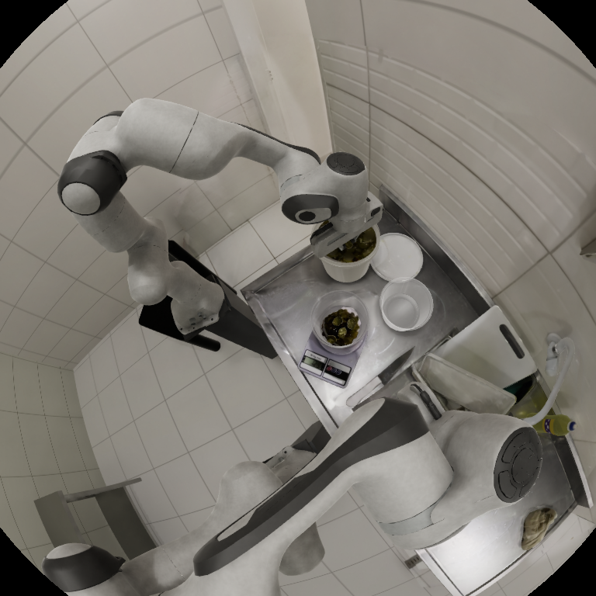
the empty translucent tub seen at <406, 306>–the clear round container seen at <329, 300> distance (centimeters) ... 25.9
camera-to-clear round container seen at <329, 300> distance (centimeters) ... 72.0
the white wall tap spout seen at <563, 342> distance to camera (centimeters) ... 36.8
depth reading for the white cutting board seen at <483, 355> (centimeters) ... 64.3
